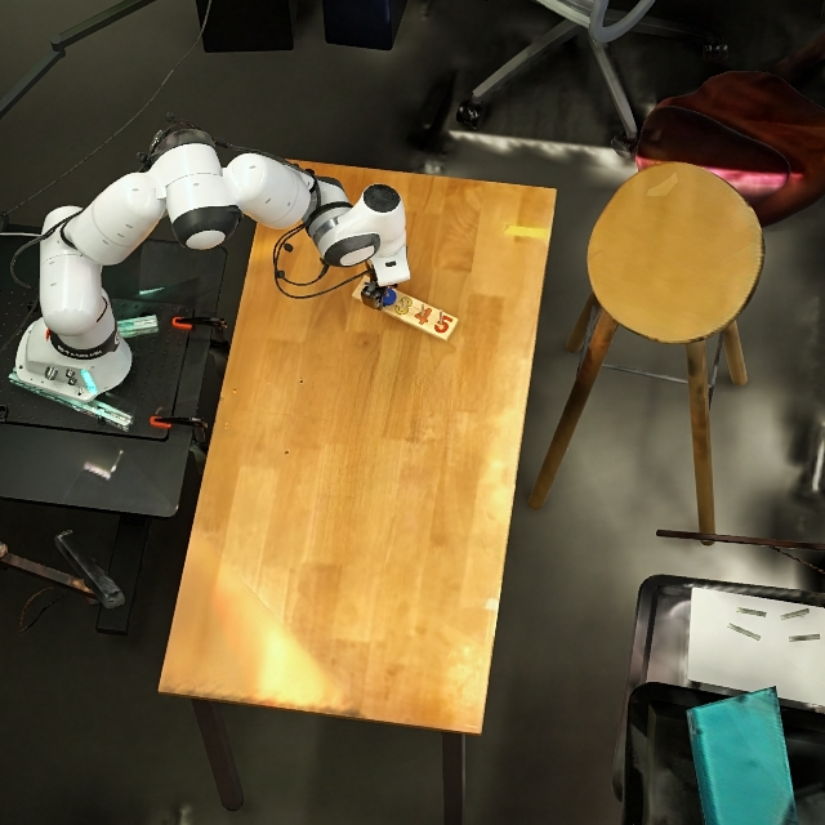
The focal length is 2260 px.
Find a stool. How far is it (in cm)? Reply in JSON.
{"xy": [696, 232], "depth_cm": 455.7}
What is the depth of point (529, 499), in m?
5.160
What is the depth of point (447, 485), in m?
4.327
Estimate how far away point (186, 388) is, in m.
4.437
